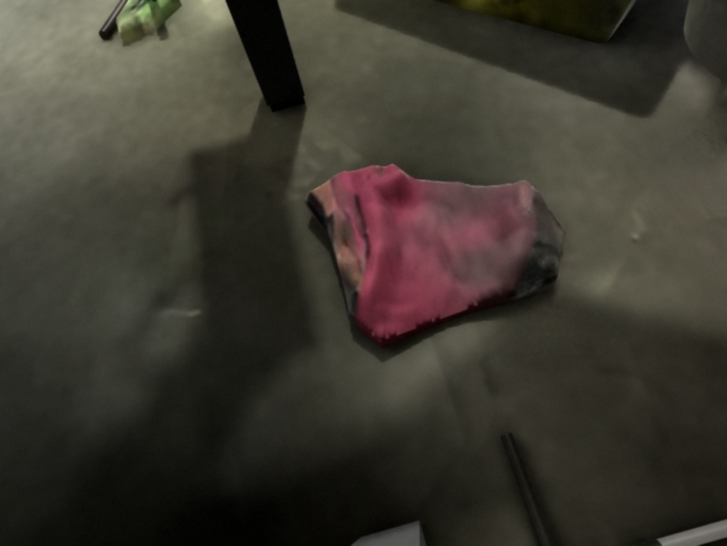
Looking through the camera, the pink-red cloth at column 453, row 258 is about 0.392 metres away.
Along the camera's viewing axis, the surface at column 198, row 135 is 0.514 metres out.
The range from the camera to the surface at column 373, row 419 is 0.369 metres.
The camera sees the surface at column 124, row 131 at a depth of 0.528 metres.
